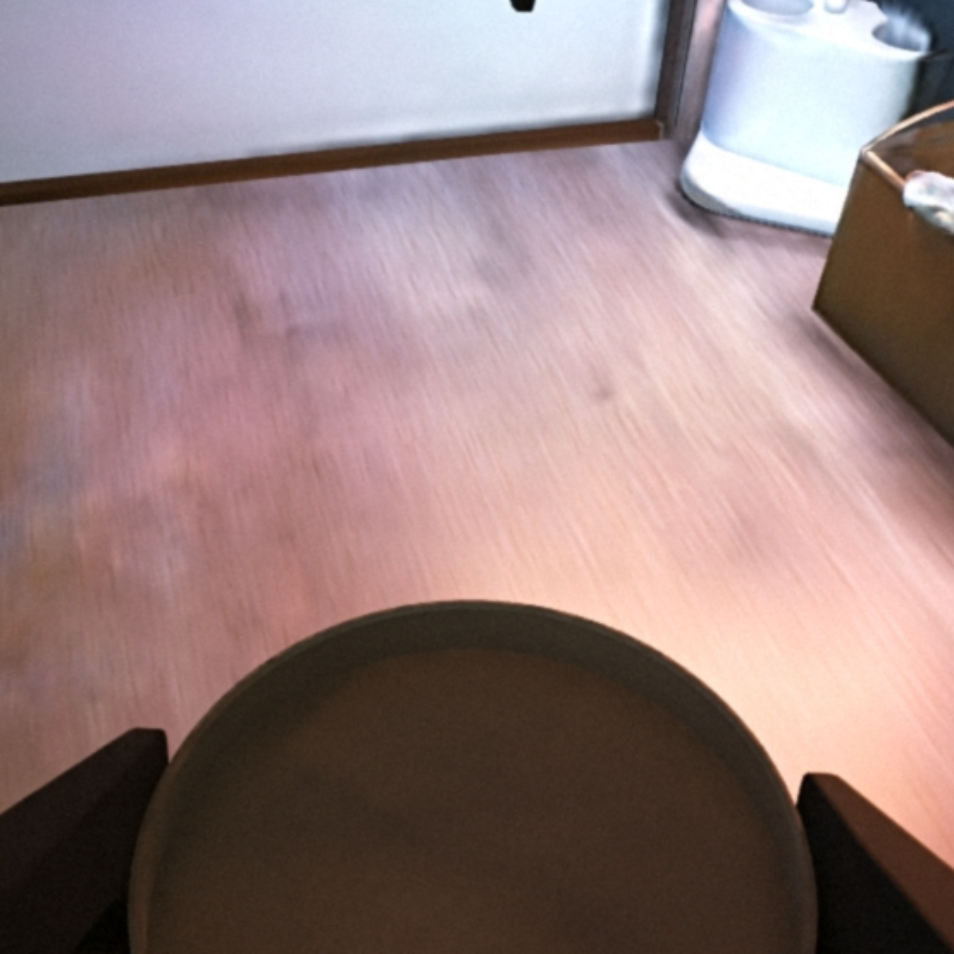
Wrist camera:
(1) Please give the horizontal and the vertical move that line up the jaws with point (436, 672). Report lengths in centimetres.
Solution: 0.5 cm to the left / 0.4 cm up
(2) So if I just push forward from here, do I pass within 3.9 cm of point (298, 644)?
Solution: Yes
(3) How far forward must the end effector still travel before its fingertips draw level with point (436, 672) (centimetres)?
Solution: 1.4 cm
(4) In the approach direction, what's the distance between the fingertips and point (298, 644) (centimetres)?
Solution: 0.9 cm
